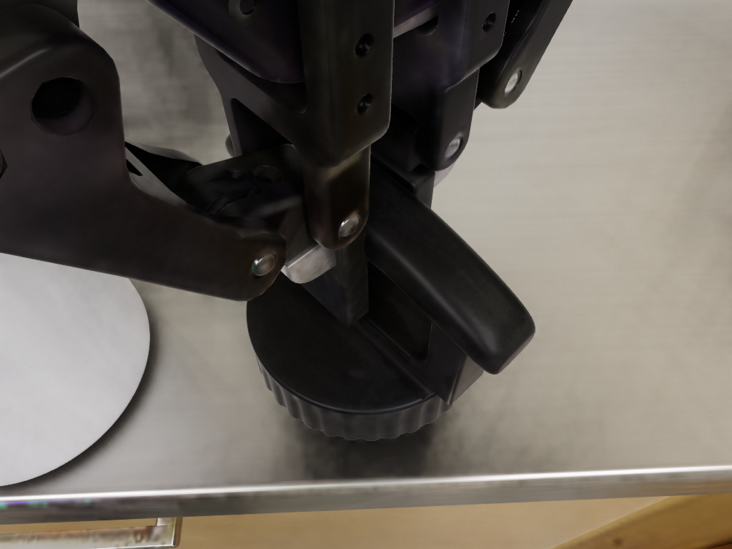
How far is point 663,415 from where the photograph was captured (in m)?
0.201

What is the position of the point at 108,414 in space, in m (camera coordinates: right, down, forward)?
(-0.086, 0.047, 0.191)

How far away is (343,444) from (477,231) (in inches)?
4.15

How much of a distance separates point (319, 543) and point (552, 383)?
16.17 inches

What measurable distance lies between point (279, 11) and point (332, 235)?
0.043 meters

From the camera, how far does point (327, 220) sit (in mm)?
99

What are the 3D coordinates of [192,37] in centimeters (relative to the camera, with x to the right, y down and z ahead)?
(-9.5, -12.9, 31.2)

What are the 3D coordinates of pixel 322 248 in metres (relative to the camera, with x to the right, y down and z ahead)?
(-0.009, -0.005, 0.114)

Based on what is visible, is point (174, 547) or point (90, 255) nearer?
point (90, 255)

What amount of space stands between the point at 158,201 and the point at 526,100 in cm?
25.2

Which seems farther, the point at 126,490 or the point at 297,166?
the point at 126,490

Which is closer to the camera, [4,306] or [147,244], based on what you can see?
[147,244]

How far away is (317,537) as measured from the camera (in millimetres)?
505

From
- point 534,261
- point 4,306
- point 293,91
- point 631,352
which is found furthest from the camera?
point 534,261

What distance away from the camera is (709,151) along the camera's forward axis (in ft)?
0.873

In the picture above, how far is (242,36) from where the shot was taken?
0.067 m

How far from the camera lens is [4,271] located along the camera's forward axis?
0.427 ft

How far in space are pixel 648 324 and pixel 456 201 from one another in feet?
0.300

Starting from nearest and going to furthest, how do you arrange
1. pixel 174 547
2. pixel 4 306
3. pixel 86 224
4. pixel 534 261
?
pixel 86 224 → pixel 4 306 → pixel 534 261 → pixel 174 547

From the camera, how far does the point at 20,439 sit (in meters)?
0.165

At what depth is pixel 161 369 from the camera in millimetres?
211

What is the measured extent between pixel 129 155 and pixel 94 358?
112 mm

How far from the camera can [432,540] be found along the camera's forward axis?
556 mm
